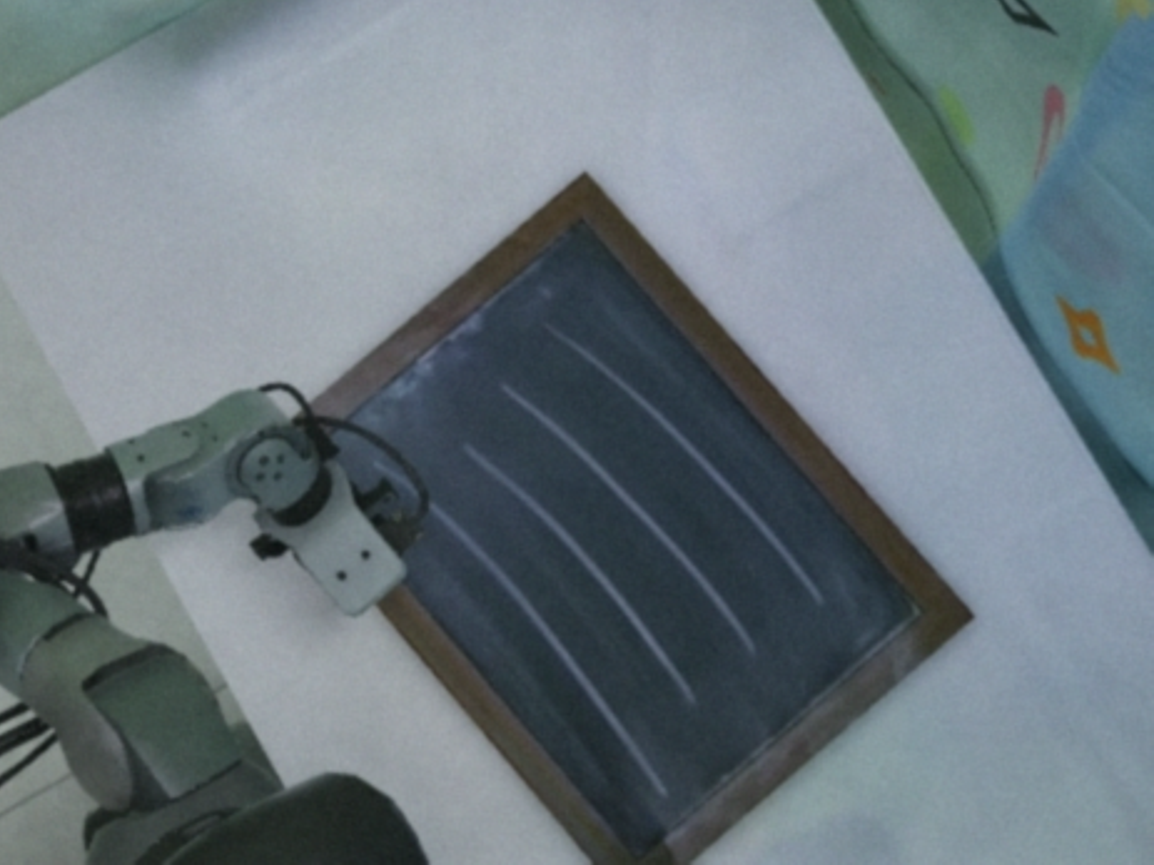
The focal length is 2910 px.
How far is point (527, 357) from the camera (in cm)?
197.9
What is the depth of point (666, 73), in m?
2.004
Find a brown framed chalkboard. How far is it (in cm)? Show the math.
Position in the image: (596, 651)
Endpoints: (416, 314), (805, 764)
Size in the image = sqrt((805 - 416)^2 + (764 - 314)^2) = 595 px
Physical size ≈ 39.9 cm
Depth = focal length * physical size / size in the image = 2910 * 39.9 / 595 = 195.1 cm
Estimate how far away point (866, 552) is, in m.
1.952
